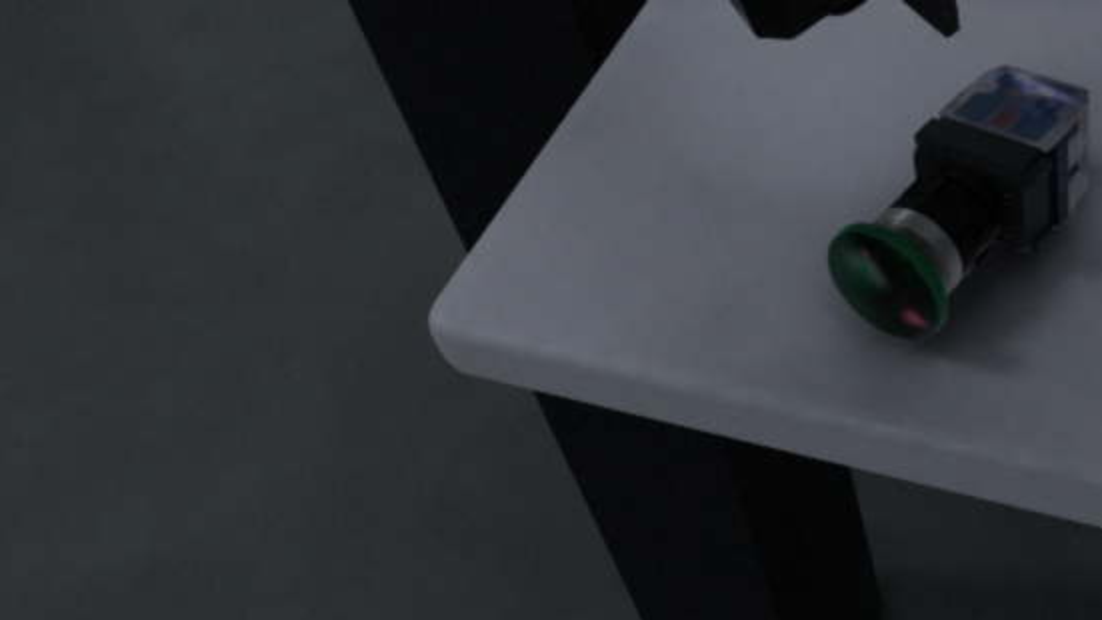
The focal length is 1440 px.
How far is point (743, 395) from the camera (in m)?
0.420
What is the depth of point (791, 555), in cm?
105.5
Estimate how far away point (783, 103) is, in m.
0.498
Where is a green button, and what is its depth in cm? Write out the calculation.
Position in the image: (1007, 185)
Edge pixels: (866, 321), (1069, 84)
Span in the image = sqrt((1069 - 866)^2 + (321 - 84)^2) = 312 px
Real span: about 9.0 cm
Distance = focal length * real span / span in the image = 1440 * 9.0 / 312 = 41.5 cm
